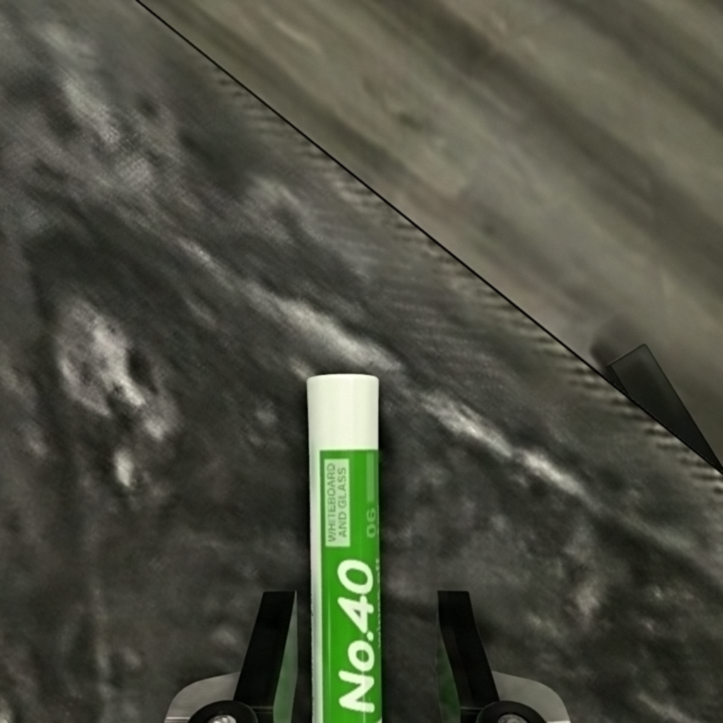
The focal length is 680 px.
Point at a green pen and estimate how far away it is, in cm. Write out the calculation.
Position in the image: (333, 433)
Endpoints: (310, 549), (379, 548)
Size in pixels = sqrt((379 - 310)**2 + (549 - 548)**2) = 69 px
True size ~ 1.7 cm
Distance = focal length * true size / size in pixels = 680 * 1.7 / 69 = 16.8 cm
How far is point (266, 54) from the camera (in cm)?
124.3
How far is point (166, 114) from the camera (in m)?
0.193
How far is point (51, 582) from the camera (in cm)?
17.5
